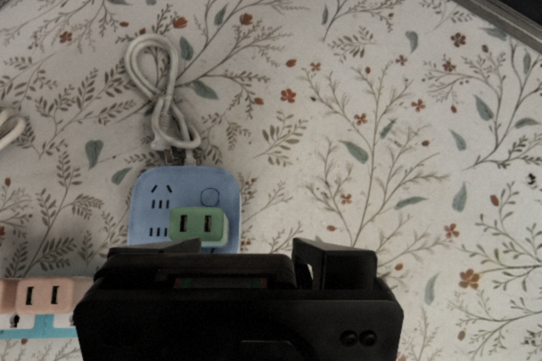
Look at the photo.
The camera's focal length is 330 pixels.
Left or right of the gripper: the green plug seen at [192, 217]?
left
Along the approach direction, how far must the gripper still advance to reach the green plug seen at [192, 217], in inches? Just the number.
1.8
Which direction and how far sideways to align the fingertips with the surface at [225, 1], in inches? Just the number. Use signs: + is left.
1.2
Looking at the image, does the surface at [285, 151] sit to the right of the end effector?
Yes.
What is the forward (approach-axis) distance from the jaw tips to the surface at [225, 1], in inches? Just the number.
10.0
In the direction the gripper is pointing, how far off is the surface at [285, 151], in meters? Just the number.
0.155
